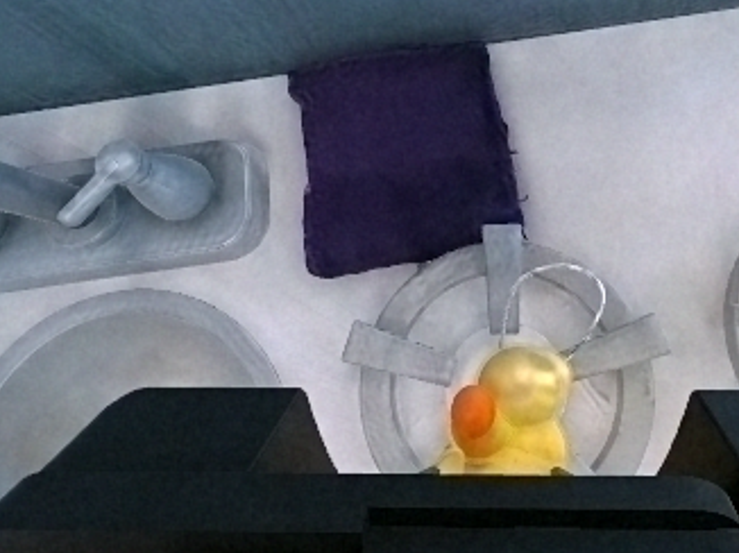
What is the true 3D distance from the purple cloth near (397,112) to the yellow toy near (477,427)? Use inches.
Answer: 6.4 in
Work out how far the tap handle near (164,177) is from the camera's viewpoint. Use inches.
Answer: 8.9 in
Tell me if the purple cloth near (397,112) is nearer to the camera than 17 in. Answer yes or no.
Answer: yes
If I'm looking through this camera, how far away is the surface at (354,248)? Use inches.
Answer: 9.3 in
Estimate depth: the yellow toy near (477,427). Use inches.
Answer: 5.2 in
